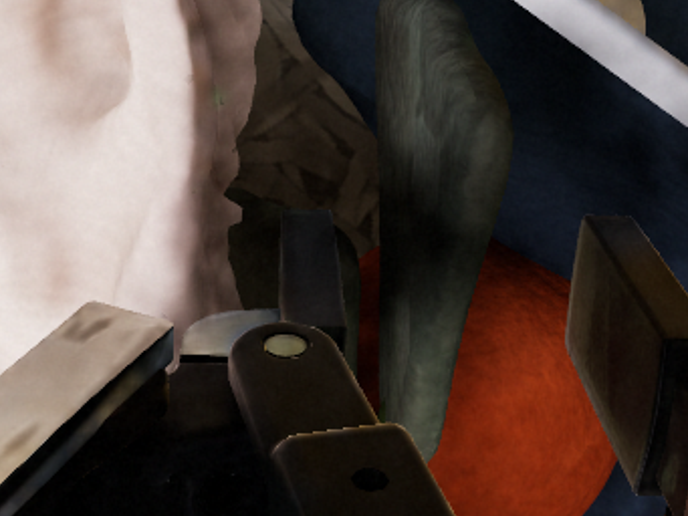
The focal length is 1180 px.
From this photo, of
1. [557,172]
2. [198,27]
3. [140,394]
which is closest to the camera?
[140,394]

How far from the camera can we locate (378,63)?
197 millimetres

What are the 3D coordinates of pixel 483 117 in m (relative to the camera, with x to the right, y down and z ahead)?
(0.017, -0.017, 0.148)

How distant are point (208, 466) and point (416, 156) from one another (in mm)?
67

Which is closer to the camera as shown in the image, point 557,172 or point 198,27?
point 198,27

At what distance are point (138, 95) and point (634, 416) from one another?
0.076 m

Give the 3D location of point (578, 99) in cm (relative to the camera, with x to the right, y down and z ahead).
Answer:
(3.7, -2.5, 18.9)

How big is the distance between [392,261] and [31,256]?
0.058 metres

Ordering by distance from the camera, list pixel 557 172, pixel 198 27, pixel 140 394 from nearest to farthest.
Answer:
pixel 140 394
pixel 198 27
pixel 557 172

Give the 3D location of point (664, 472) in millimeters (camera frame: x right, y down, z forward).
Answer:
(37, 25, 141)

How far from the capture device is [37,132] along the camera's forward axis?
17.5 centimetres

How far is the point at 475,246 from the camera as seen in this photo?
0.159m

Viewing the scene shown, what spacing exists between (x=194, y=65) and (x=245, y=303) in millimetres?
60

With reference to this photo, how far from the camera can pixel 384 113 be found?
0.195 metres

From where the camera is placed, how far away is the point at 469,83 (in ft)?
0.496

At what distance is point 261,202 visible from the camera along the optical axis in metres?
0.195

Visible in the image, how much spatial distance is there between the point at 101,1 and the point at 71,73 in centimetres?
1.2

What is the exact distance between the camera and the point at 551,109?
0.634 feet

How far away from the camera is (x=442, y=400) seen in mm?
184

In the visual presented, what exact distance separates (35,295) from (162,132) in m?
0.038

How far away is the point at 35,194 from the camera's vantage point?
17.1cm

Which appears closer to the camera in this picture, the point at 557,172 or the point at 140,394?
the point at 140,394
